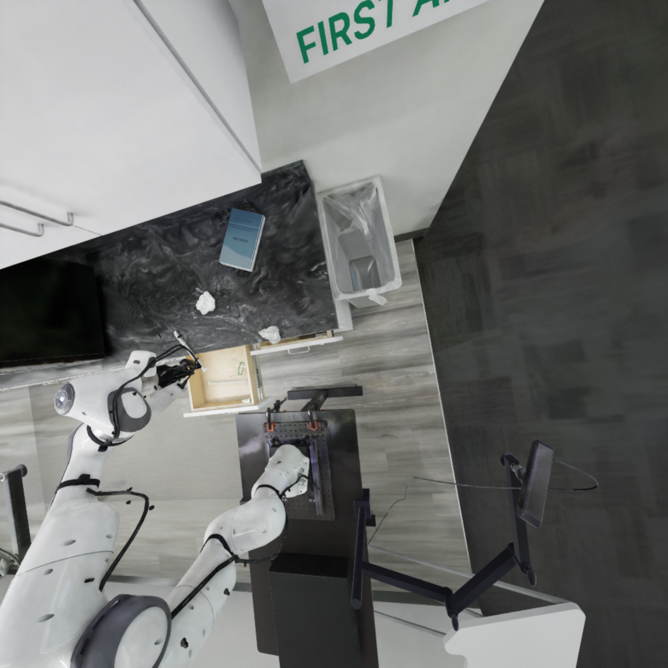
Question: For this image, determine the depth of pixel (503, 267). Answer in cm.
Answer: 150.5 cm from the camera.

Question: need distance the blue book at (232, 250) to pixel (476, 444)
Answer in cm.
Answer: Around 195.6 cm, point to point.

Question: Looking at this photo, what's the depth of the black desk at (330, 544), in cm?
Answer: Approximately 99.9 cm.

Question: What depth would a depth sensor at the camera report for the blue book at (232, 250), in cm?
Answer: It's roughly 91.3 cm from the lens.

Question: Pixel (291, 244): more than 200 cm from the lens or not? Write 1 for yes and 0 for no.
Answer: 0

Question: Pick the nearer of the lined trash bin at (356, 230) and pixel (70, 648).
Answer: Should be pixel (70, 648).

